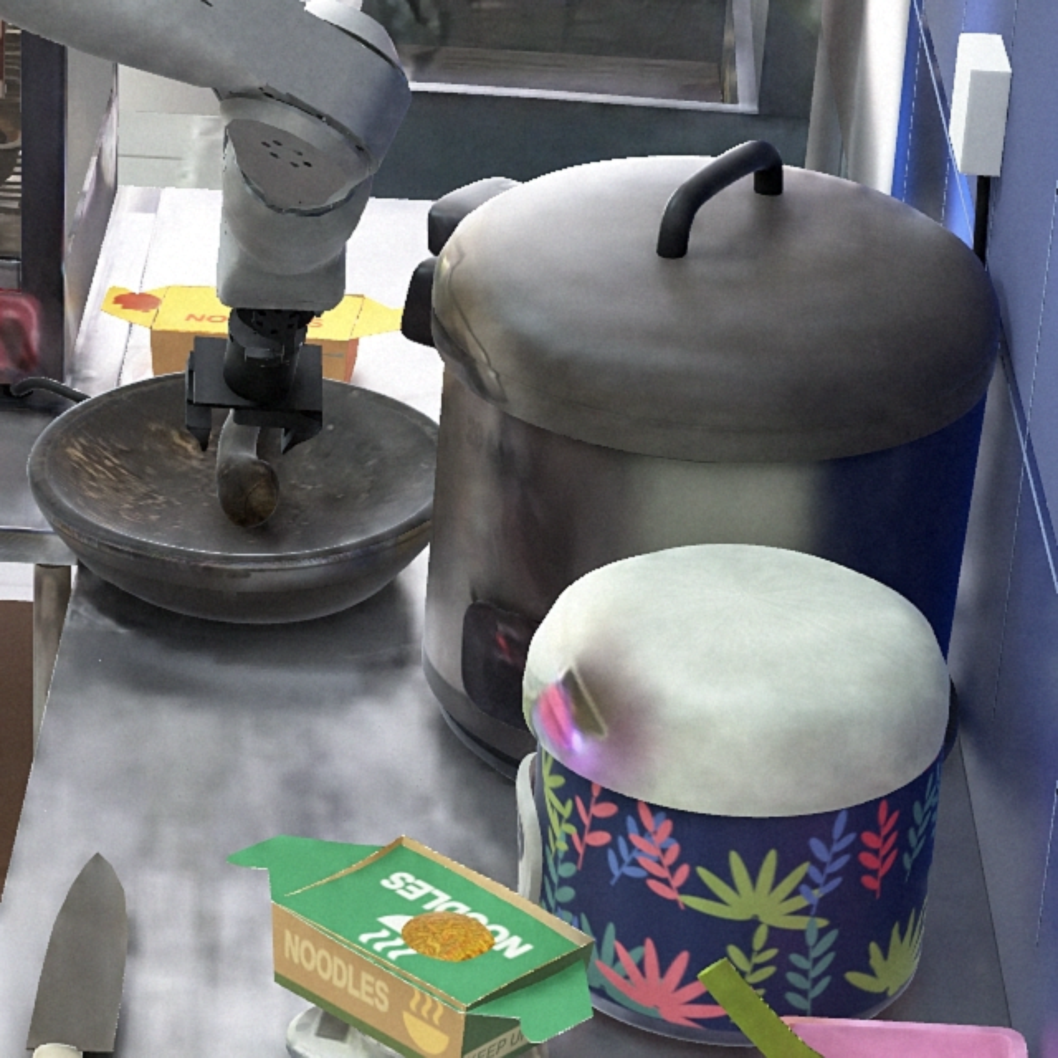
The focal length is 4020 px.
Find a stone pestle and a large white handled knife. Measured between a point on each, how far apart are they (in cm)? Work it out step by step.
Stone pestle: pixel (253, 506), depth ≈ 322.7 cm
Large white handled knife: pixel (61, 1012), depth ≈ 263.5 cm
Offset in the image plane ≈ 34.6 cm
Depth offset = 322.7 - 263.5 = 59.2 cm
Straight-line distance = √(offset in the image plane² + depth offset²) = √(34.6² + 59.2²) = 68.6 cm
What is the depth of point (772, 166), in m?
2.946
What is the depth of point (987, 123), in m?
2.973
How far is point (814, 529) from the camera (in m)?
2.815
